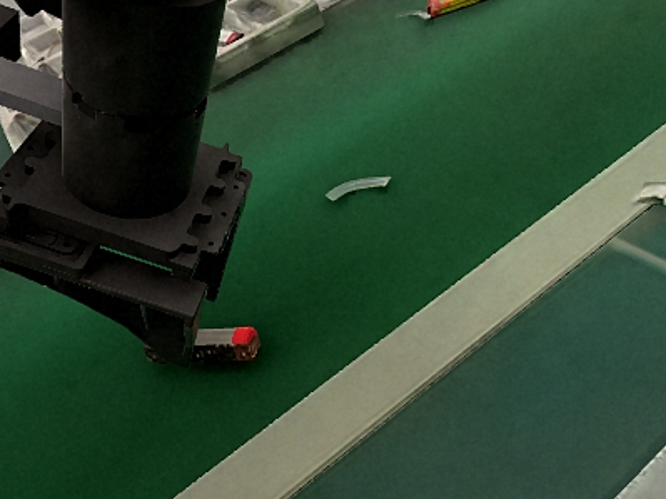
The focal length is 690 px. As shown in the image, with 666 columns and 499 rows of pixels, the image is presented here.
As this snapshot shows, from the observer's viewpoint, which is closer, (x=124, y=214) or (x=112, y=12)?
(x=112, y=12)

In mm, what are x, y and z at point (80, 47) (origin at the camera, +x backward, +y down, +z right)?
(-244, -71, -88)

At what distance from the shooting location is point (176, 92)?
258 millimetres

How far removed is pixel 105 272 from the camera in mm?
307

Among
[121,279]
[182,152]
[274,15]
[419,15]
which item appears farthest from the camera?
[274,15]

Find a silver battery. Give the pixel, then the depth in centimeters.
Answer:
(227, 342), 38.1 centimeters

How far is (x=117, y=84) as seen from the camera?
0.25 meters

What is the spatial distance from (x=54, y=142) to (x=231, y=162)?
0.266 feet

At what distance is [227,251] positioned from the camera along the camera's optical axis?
0.38m

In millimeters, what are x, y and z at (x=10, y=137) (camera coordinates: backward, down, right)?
(-655, -105, -302)

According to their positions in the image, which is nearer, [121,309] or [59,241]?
[59,241]

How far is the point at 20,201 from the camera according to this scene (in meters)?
0.29

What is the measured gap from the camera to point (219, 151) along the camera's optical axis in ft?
1.13

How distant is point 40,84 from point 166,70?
7.9cm

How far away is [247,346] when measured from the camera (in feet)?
1.23

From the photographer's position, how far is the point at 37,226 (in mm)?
307

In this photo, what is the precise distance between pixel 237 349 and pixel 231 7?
0.50 meters

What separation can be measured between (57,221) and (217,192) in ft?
0.24
